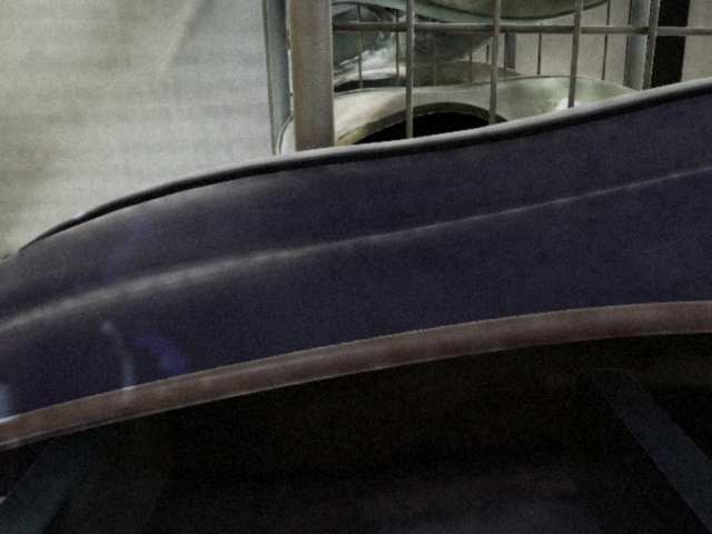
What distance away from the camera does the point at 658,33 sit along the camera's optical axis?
0.165m

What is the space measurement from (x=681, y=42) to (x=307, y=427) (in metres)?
0.737

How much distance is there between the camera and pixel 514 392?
121 millimetres

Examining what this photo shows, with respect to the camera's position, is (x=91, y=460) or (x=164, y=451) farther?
(x=164, y=451)

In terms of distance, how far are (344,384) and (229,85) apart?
599 mm

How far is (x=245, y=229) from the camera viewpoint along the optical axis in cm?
7.8

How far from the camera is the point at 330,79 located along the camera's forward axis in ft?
0.469

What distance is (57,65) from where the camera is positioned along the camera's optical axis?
588 mm

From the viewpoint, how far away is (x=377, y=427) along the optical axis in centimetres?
11.9

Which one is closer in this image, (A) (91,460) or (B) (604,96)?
(A) (91,460)

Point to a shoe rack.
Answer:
(313, 21)

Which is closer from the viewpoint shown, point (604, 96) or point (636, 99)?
point (636, 99)

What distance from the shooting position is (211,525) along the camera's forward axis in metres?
0.103

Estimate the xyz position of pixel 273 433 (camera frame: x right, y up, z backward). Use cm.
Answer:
(-2.0, -4.0, -11.6)

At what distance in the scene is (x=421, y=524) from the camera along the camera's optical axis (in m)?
0.097

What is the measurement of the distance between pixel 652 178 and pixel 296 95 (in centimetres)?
9.7

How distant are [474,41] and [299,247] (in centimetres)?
53.4

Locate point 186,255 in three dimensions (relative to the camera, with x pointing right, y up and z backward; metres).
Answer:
(-0.025, 0.002, -0.073)
